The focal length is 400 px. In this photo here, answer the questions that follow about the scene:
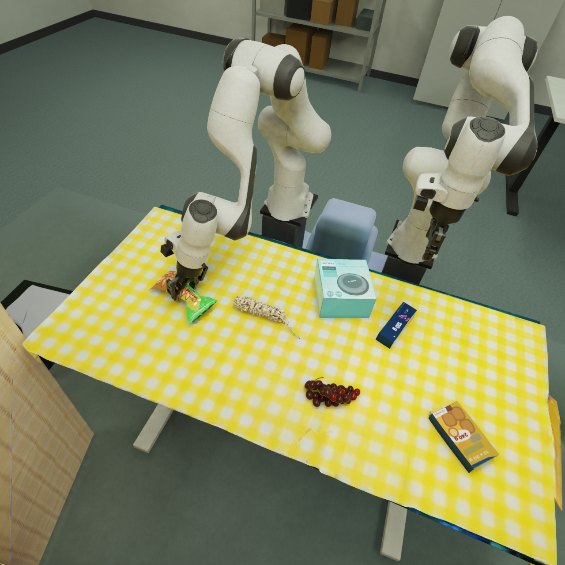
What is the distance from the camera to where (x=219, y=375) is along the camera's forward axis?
108.6 cm

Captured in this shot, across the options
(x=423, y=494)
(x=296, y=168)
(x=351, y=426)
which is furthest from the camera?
(x=296, y=168)

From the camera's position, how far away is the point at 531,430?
1.047 meters

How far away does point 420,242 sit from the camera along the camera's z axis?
1.368 m

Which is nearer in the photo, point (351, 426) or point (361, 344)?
point (351, 426)

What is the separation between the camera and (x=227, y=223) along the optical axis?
106.9 cm

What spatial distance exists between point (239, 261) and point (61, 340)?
585mm

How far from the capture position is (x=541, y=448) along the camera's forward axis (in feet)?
3.336

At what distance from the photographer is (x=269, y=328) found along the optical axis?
1.202 meters

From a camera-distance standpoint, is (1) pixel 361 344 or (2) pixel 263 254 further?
(2) pixel 263 254

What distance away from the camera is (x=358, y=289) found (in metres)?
1.202

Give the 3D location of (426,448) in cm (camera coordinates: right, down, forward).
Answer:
(35.9, 41.2, 99.5)

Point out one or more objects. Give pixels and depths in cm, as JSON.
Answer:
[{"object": "teal box", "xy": [335, 285], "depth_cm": 120.2}, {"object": "dark red grapes", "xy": [340, 393], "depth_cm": 103.9}, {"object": "snack bag", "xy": [197, 307], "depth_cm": 117.7}, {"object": "dark blue carton", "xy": [402, 320], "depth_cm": 121.0}, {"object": "speckled rope", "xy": [243, 303], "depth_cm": 120.2}]

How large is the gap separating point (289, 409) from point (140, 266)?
2.258 feet

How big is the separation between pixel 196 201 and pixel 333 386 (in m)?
0.594

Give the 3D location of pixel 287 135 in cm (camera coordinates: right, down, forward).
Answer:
(1.5, -47.4, 129.2)

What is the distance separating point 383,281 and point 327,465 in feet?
2.122

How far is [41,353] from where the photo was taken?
1088mm
